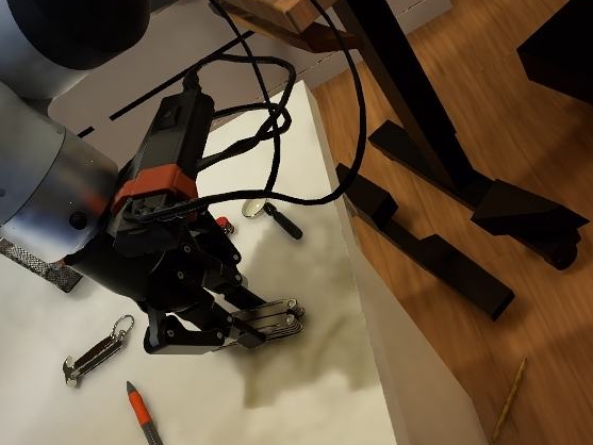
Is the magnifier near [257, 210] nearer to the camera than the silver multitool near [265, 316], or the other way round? silver multitool
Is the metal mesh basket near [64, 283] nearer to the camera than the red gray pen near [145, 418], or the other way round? red gray pen
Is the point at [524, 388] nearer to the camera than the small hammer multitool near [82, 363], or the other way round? small hammer multitool near [82, 363]
